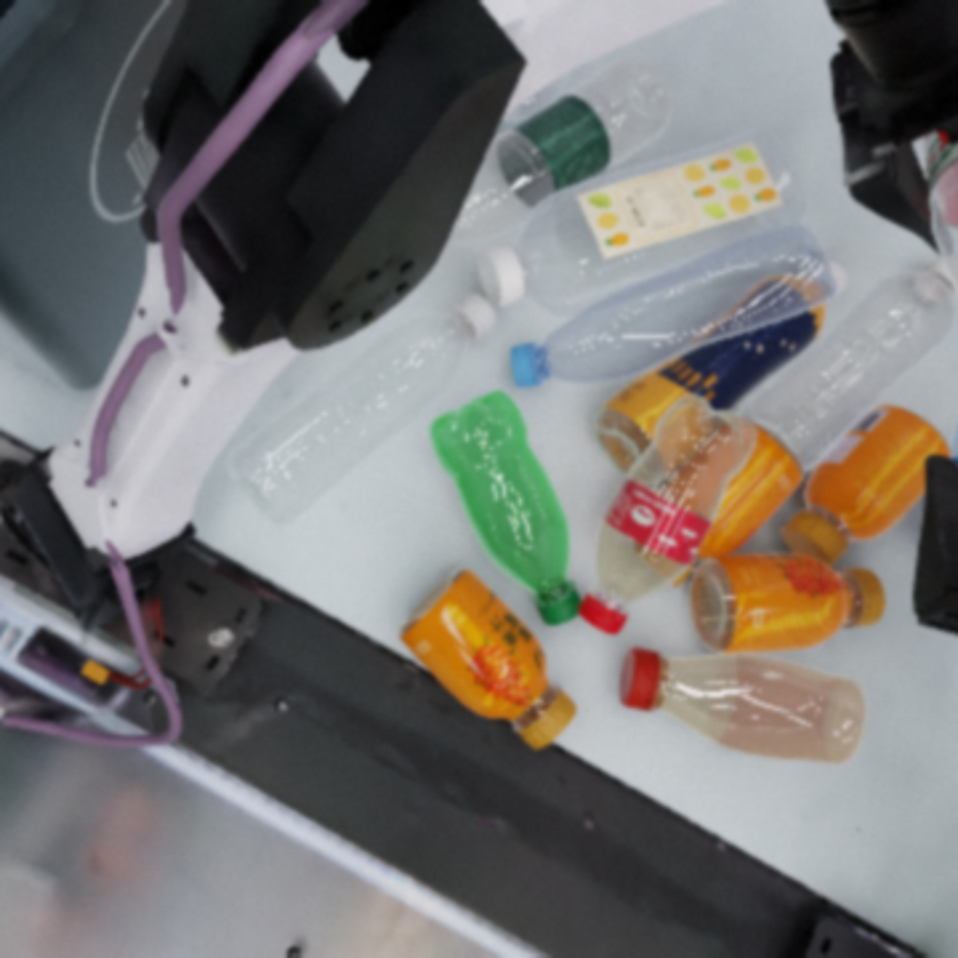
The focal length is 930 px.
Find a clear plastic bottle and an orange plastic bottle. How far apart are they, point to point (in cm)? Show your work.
Clear plastic bottle: at (735, 294), depth: about 61.0 cm
Orange plastic bottle: at (490, 653), depth: about 57.2 cm
Offset in the image plane: about 28.2 cm
Depth offset = 61.0 - 57.2 = 3.8 cm
Distance = sqrt(offset in the image plane^2 + depth offset^2) = sqrt(28.2^2 + 3.8^2) = 28.5 cm
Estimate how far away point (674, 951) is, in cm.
60.5
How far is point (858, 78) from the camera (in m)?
0.483
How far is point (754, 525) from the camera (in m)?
0.619
